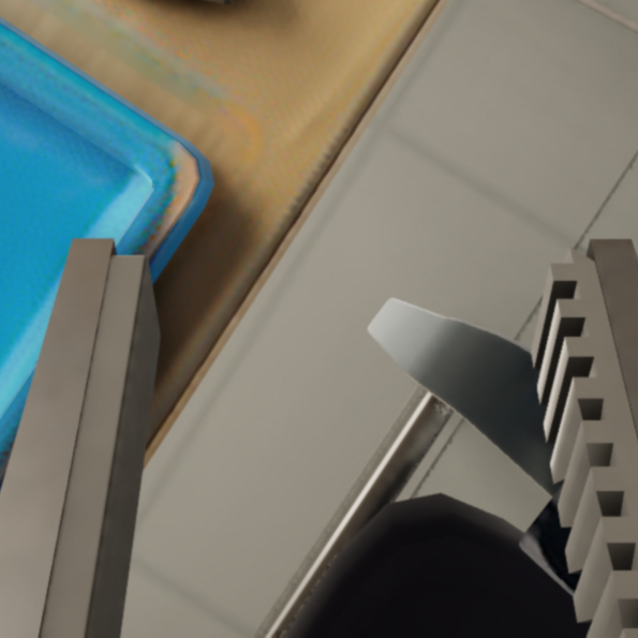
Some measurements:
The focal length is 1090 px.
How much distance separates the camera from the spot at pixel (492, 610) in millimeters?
around 409 millimetres
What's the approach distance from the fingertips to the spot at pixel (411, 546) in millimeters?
around 143 millimetres
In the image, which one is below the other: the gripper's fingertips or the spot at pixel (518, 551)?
the spot at pixel (518, 551)
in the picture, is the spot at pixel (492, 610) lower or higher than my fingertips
lower
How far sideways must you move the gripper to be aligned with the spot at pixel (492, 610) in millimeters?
right by 61 millimetres
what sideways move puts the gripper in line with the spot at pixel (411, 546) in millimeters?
right by 31 millimetres
